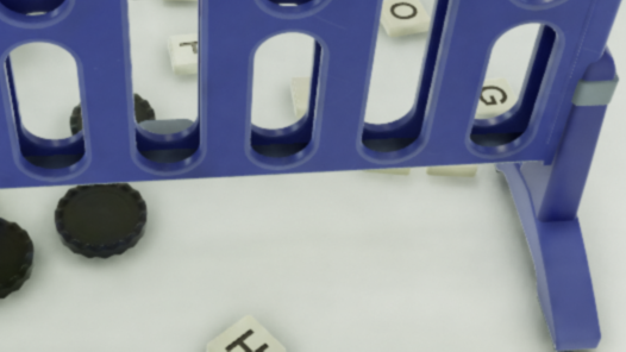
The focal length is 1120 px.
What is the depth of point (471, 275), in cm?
39.3
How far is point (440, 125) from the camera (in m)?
0.347
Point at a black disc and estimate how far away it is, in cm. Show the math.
Pixel: (123, 209)
Opposite edges: (55, 221), (147, 221)
Apparent size = 147 − 55 = 92 px
True size ≈ 3.2 cm
Distance = focal length × true size / apparent size = 1120 × 3.2 / 92 = 39.0 cm
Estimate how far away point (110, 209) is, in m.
0.399
